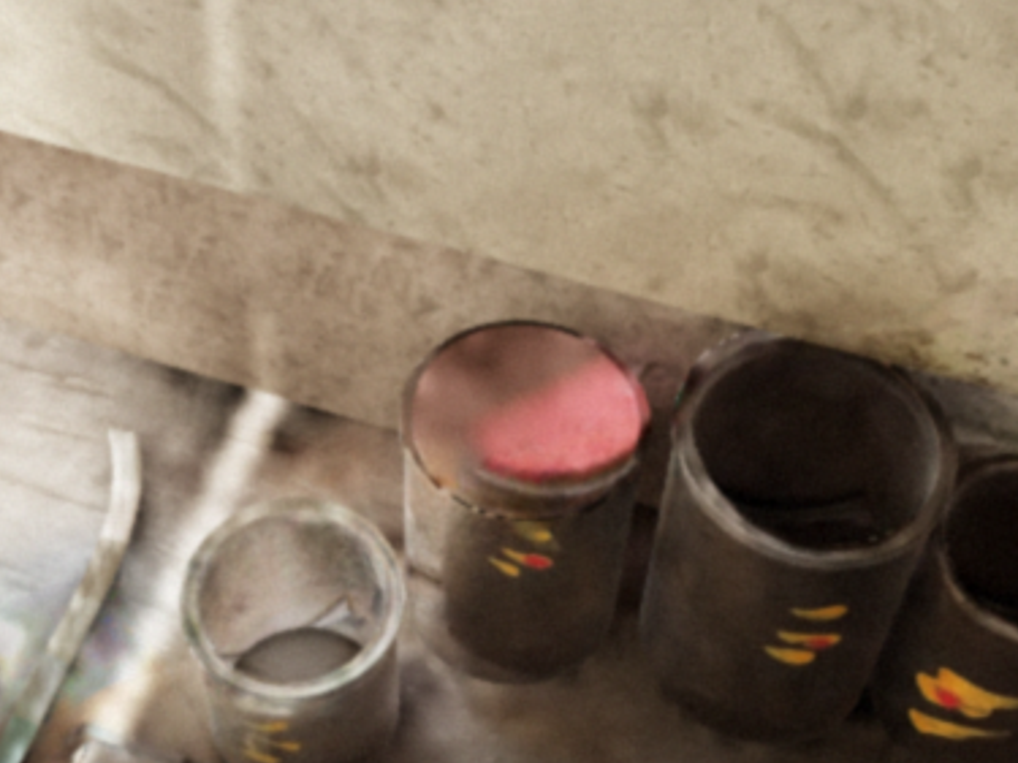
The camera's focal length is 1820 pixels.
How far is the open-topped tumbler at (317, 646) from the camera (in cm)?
82.2
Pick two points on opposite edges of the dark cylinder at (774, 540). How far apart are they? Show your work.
True size ≈ 11.5 cm
Edge pixels: (659, 511), (909, 576)
Size in the image = √((909 - 659)² + (576 - 511)²) = 258 px
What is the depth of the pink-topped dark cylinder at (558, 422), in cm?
82.6
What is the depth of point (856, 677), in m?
0.877
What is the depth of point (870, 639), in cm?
84.6
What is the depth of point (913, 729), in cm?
88.8
